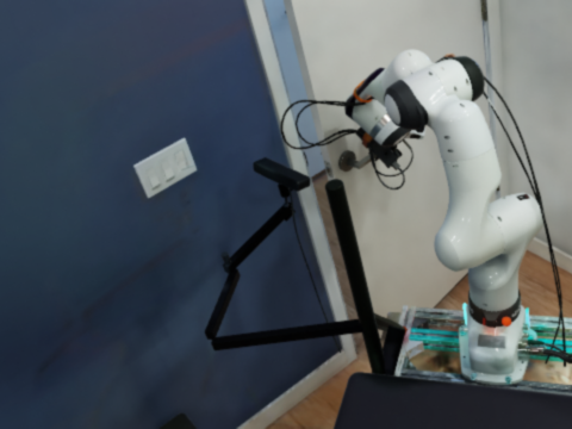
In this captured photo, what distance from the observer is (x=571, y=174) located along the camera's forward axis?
2.599 m

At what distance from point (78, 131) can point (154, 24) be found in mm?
326

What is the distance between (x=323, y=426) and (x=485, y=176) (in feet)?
4.710

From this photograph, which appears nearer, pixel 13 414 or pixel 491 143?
pixel 491 143

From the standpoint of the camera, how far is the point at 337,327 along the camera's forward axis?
61.86 inches

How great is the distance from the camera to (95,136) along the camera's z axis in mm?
1820

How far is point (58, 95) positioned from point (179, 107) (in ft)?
1.065

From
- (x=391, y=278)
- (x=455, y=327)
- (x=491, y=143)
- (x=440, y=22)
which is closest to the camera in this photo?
(x=491, y=143)

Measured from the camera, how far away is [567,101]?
2431 millimetres

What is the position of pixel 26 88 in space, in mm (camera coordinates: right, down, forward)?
(-600, -291, 1675)

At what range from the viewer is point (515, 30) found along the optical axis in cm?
246.1

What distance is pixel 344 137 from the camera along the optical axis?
2.161 meters

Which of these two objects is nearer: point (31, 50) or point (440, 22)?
point (31, 50)

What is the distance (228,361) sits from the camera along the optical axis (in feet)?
7.924

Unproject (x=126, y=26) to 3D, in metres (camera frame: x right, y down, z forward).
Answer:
(-0.386, -0.456, 1.752)

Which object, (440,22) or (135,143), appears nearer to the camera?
(135,143)

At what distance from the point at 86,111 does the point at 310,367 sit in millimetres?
1354

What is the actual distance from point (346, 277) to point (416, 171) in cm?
83.4

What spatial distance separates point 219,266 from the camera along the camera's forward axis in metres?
2.226

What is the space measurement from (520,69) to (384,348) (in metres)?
1.368

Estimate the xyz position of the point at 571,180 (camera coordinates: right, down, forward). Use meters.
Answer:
(1.049, -0.125, 2.615)

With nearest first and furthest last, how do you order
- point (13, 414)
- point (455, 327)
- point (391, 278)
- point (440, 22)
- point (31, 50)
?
1. point (31, 50)
2. point (455, 327)
3. point (13, 414)
4. point (440, 22)
5. point (391, 278)

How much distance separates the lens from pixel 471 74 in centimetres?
149.1
